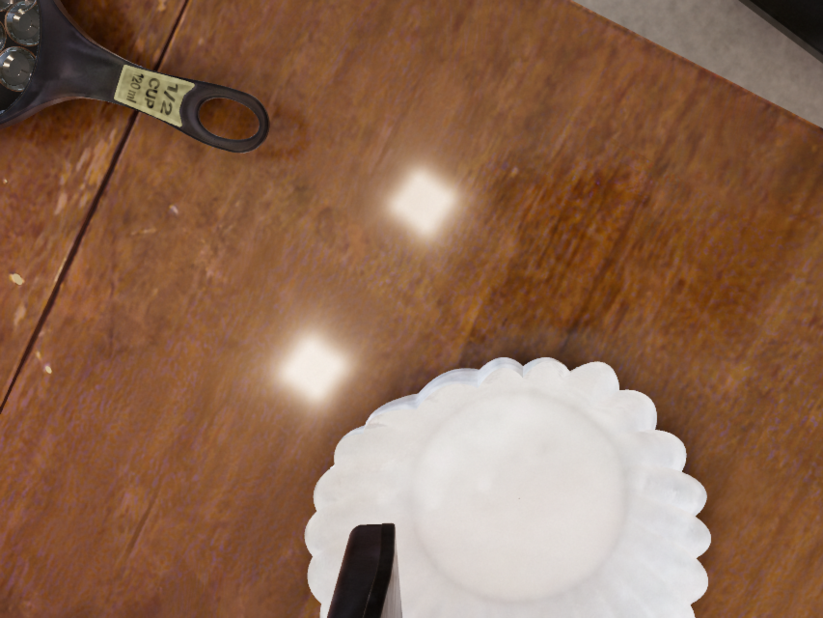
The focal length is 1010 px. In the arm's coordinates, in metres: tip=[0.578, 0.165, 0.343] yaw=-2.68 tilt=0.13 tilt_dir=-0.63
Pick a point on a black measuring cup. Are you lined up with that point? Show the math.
Black measuring cup: at (53, 81)
Spot straight below the gripper: (589, 333)
Offset right in the picture: about -0.199 m
Offset up in the picture: about 0.101 m
Picture right, in the arm's axes = (cos(yaw), sin(yaw)) = (cos(-2.68), sin(-2.68)) = (-0.895, -0.445)
Picture up, in the arm's axes = (-sin(yaw), cos(yaw)) = (0.445, -0.895)
Move = offset right * picture right + offset up * picture up = -0.199 * (-0.895, -0.445) + 0.101 * (0.445, -0.895) = (0.223, -0.002) m
New position = tip + move = (0.578, 0.165) + (0.223, -0.002) = (0.801, 0.163) m
Distance to move = sqrt(0.223^2 + (-0.002)^2) = 0.223 m
Lined up (within 0.02 m)? 0.223 >= 0.02, so no
